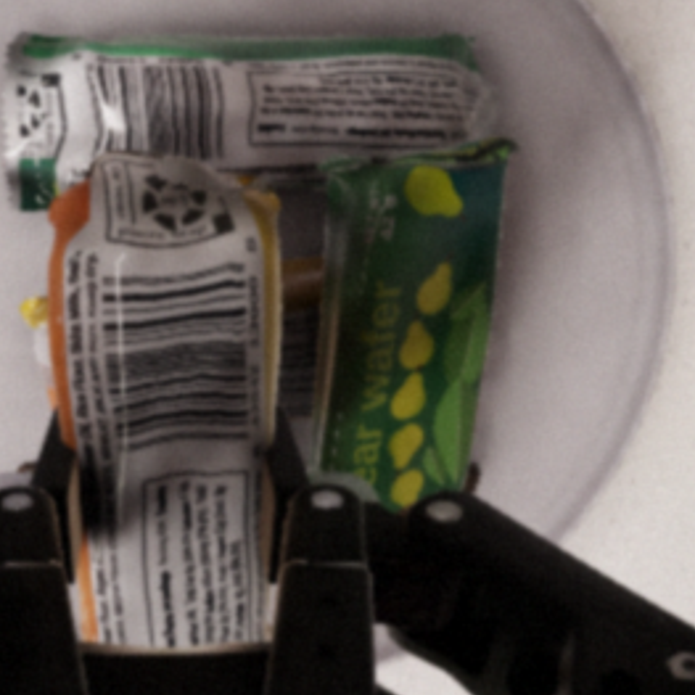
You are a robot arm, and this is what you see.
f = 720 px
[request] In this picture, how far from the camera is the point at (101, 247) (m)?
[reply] 0.115 metres.
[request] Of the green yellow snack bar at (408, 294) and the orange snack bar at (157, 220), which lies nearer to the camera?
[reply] The orange snack bar.
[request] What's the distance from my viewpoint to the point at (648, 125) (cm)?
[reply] 20.0 centimetres.
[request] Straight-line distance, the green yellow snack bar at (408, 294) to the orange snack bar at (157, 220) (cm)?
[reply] 6.6 centimetres.
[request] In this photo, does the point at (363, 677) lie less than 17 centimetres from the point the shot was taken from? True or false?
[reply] True.
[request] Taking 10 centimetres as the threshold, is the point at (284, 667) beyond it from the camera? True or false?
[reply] False.
